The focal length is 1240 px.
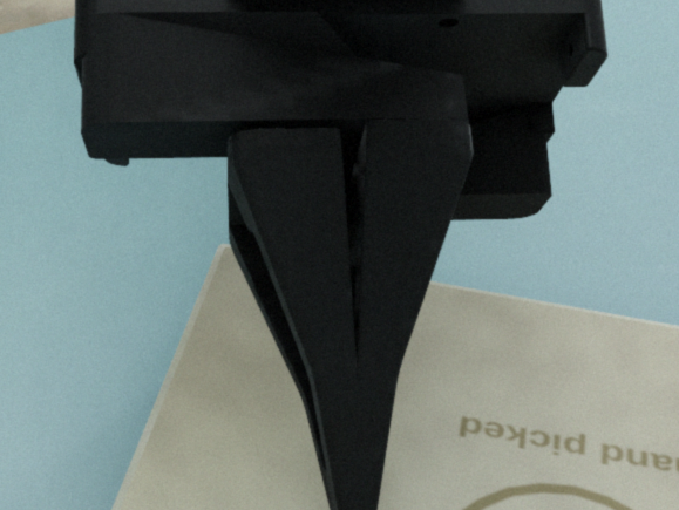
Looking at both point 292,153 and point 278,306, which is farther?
point 278,306

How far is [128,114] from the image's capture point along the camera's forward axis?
0.727 ft

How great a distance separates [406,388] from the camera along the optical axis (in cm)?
27.5

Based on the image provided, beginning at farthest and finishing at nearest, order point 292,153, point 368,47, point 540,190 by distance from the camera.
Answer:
1. point 540,190
2. point 368,47
3. point 292,153

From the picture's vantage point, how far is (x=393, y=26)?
9.35 inches

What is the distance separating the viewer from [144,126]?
0.223 metres

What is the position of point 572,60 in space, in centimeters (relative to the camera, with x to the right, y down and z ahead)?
(4.6, -3.8, 24.3)

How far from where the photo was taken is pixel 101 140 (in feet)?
0.752

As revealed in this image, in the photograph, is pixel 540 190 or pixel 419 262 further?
pixel 540 190

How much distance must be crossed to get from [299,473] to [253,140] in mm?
74

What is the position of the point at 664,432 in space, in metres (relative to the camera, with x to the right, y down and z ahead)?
(0.070, 0.038, 0.270)

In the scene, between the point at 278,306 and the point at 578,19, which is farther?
the point at 278,306

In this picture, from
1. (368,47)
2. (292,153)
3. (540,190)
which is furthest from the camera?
(540,190)

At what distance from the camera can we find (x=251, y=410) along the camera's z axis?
0.268m

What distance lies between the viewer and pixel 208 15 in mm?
228

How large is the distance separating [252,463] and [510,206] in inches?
3.27

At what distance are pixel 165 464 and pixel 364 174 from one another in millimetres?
76

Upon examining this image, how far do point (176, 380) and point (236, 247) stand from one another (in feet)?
0.104

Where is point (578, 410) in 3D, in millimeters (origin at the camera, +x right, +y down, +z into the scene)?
(52, 34, 273)

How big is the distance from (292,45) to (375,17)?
0.055 ft

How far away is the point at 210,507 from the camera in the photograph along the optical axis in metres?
0.249

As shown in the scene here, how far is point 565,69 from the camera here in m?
0.249
